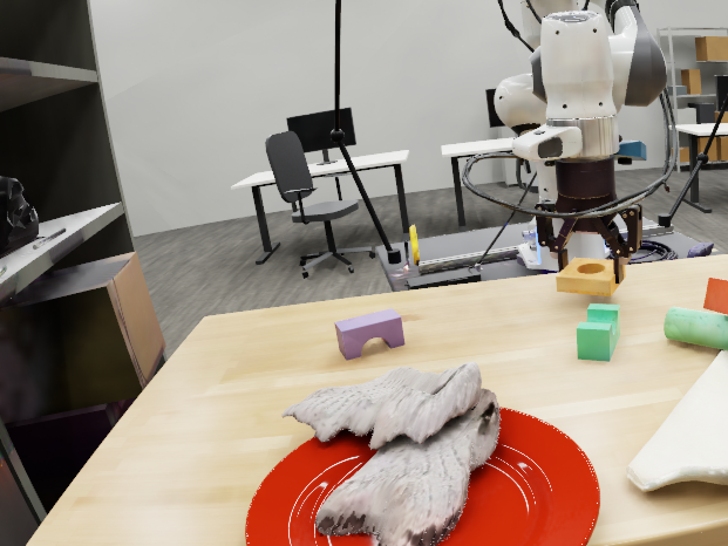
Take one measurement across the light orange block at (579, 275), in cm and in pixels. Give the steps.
Actual size ~ 7.6 cm
Opposite edges: (558, 274), (615, 278)
Size in the image = sqrt((615 - 558)**2 + (278 - 274)**2) = 57 px
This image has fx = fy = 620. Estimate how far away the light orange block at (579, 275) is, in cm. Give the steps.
Depth = focal length * actual size / size in the image = 620 * 7.6 / 57 = 82.7 cm
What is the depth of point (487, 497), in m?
0.451
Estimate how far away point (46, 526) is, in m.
0.455
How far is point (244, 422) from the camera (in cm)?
60.9
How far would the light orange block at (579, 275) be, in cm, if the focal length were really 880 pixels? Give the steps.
Depth = focal length * actual size / size in the image = 880 * 7.6 / 57 = 117.3 cm
